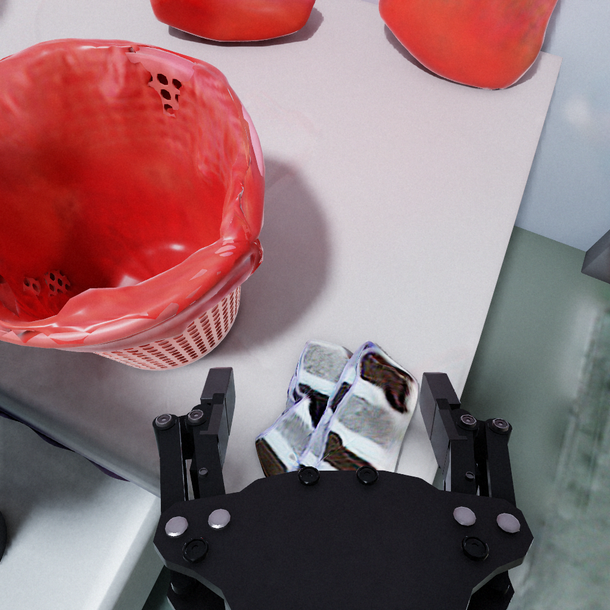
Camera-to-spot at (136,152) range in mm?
roughly 545 millimeters
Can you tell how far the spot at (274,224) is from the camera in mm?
roughly 691 millimeters
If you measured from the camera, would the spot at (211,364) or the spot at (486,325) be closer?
the spot at (211,364)
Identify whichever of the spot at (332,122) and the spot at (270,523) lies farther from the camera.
the spot at (332,122)
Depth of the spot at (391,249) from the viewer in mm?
roughly 675 millimeters
